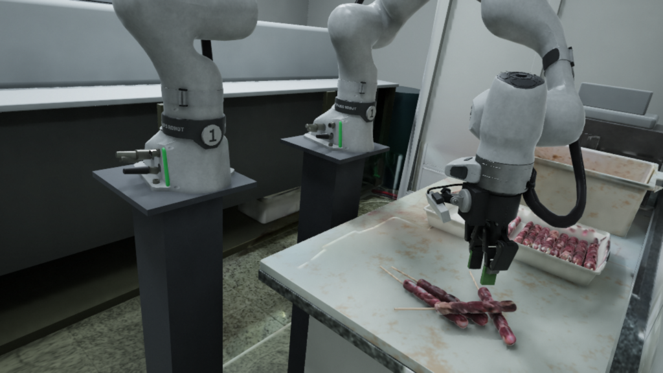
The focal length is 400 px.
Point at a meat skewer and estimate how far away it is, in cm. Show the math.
Position in the image: (501, 306)
Endpoints: (394, 309), (516, 306)
Size in pixels = sqrt((516 - 394)^2 + (309 - 306)^2) = 122 px
True size ≈ 21.8 cm
Distance from the camera = focal length * true size / size in pixels = 400 * 21.8 / 122 = 71.5 cm
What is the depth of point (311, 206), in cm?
125.7
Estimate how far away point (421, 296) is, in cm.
77.2
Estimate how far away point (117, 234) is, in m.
1.855
